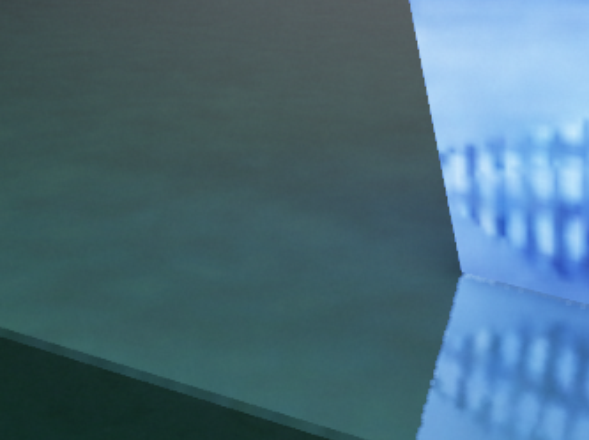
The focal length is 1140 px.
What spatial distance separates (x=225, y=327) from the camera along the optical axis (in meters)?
0.293

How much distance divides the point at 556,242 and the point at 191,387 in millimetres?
106

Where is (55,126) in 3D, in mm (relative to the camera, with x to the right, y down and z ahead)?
(-103, -40, 498)

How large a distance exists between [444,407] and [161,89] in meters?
0.350

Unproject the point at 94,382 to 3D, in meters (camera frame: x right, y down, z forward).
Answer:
(-0.046, 0.037, 0.265)

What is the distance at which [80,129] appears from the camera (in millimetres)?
491

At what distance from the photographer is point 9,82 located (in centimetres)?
58.6

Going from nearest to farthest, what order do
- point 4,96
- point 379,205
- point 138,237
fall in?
1. point 138,237
2. point 379,205
3. point 4,96

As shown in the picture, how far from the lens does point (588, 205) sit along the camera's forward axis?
291mm

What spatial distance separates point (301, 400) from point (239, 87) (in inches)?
13.24

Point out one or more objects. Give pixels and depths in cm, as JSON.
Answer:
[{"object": "small blue basket", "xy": [566, 39], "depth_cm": 27.7}]

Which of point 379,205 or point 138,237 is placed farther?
point 379,205

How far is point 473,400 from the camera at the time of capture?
25.4 centimetres

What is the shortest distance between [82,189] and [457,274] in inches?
5.87

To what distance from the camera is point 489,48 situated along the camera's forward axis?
29.2cm

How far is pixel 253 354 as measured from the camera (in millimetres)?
278

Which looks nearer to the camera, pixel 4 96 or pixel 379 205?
pixel 379 205

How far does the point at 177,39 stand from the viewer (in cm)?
70.7
